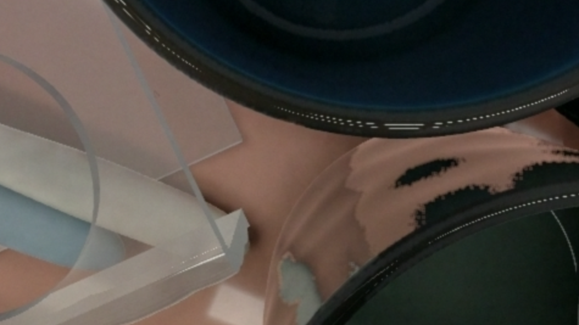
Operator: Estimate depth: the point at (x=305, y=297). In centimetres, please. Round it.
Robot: It's 10 centimetres away.
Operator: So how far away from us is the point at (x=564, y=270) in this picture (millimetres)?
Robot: Somewhere near 169 millimetres.
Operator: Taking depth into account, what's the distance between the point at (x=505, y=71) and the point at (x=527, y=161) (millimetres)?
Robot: Roughly 14 millimetres.
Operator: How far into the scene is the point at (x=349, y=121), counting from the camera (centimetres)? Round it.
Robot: Looks like 8 centimetres.
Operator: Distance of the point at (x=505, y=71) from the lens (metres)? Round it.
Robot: That's 0.09 metres.
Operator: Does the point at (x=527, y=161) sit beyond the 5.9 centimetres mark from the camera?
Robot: yes
